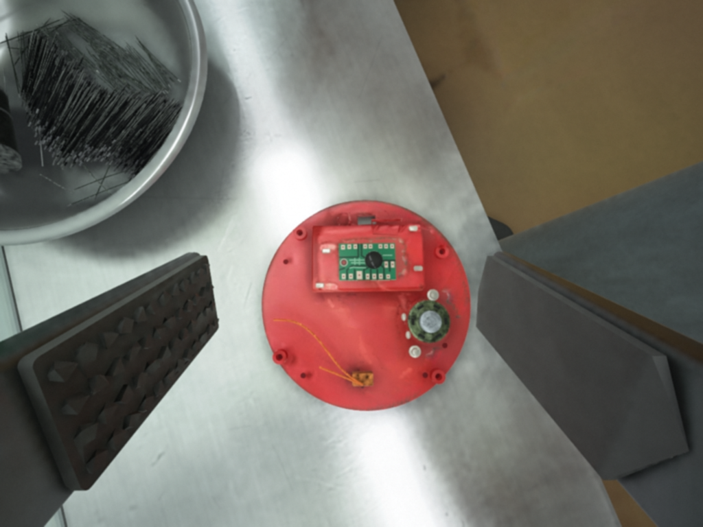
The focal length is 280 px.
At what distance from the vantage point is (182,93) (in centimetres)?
18.6

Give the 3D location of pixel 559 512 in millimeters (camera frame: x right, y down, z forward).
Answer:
(119, 143, 163)

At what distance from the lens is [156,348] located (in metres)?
0.06

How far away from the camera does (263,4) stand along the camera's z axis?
201mm

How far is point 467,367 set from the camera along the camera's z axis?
0.565 feet

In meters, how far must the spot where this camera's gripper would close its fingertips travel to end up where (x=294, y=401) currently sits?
0.11

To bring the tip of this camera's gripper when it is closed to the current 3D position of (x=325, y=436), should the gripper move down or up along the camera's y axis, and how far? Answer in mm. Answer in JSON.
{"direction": "down", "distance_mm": 93}

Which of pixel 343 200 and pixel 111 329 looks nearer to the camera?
pixel 111 329

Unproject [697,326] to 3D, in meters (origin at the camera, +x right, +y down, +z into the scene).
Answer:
(0.271, 0.049, 0.223)

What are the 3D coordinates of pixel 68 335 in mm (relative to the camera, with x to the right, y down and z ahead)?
(-43, 11, 43)

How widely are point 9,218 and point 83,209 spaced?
3.5 centimetres

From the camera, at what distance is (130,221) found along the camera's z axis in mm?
182

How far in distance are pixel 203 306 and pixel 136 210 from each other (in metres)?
0.15

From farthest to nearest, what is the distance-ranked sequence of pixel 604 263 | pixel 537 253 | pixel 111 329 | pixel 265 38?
pixel 537 253 → pixel 604 263 → pixel 265 38 → pixel 111 329

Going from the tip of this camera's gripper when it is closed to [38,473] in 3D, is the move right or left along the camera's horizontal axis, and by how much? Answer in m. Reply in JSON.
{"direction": "left", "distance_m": 0.043}

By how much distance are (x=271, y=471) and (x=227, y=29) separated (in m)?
0.29

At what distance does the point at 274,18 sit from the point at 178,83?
8.1 centimetres

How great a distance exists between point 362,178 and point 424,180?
41 mm

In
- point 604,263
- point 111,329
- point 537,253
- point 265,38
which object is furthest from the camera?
point 537,253

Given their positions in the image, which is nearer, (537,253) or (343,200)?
(343,200)

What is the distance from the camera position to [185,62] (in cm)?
18.2

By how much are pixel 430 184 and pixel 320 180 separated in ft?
0.23

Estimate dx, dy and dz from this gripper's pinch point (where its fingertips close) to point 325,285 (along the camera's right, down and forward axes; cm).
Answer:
(-1.4, 0.4, 7.2)

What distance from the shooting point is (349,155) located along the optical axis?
7.41 inches

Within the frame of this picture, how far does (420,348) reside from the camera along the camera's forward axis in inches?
6.66

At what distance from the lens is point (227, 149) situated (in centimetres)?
18.8
